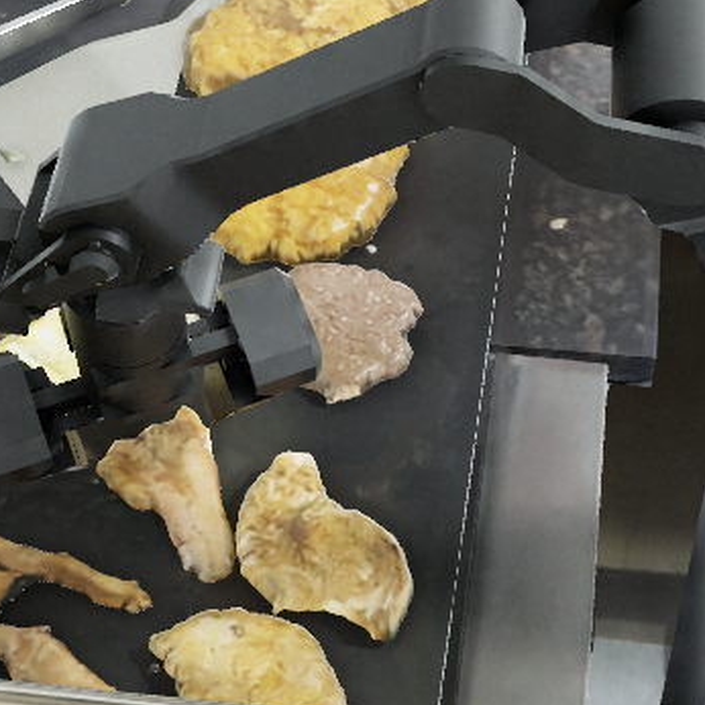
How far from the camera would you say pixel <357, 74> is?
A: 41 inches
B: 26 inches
B
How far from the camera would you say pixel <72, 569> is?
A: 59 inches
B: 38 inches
B
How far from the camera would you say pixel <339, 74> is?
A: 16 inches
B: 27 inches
B
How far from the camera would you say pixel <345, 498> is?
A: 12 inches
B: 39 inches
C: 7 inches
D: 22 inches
B
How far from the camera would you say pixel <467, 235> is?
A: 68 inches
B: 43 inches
B
